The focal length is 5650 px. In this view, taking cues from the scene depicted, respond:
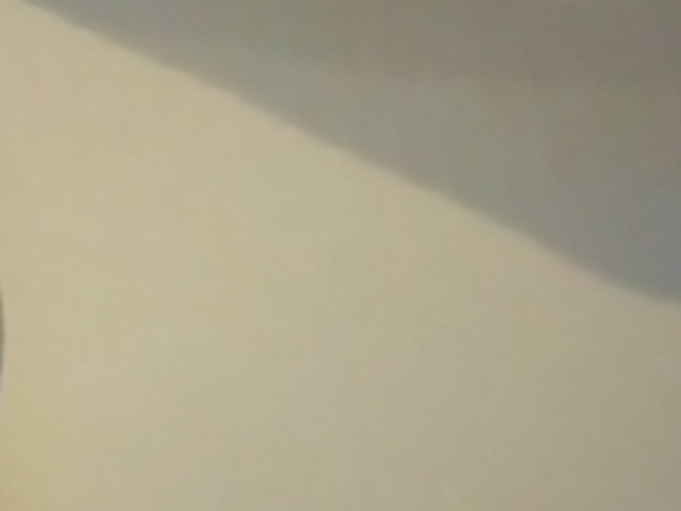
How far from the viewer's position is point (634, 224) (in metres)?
0.591

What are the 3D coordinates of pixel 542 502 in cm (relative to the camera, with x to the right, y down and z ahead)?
(2.1, 2.5, 57.6)

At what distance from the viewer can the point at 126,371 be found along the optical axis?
1.896 ft

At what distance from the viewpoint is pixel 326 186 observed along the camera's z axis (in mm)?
589

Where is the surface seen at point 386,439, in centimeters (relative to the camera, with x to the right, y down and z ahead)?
(0.5, 1.9, 57.7)

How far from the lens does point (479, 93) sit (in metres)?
0.596

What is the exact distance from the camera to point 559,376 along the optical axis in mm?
582

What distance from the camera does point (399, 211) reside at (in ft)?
1.932

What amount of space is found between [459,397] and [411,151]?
2.8 centimetres

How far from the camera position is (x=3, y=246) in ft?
1.911

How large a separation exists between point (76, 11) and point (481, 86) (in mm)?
44

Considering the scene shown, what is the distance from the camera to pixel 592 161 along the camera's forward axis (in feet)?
1.947

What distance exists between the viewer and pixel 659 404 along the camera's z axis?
0.582 metres

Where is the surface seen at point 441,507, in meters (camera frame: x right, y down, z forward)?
(0.010, 0.026, 0.575)
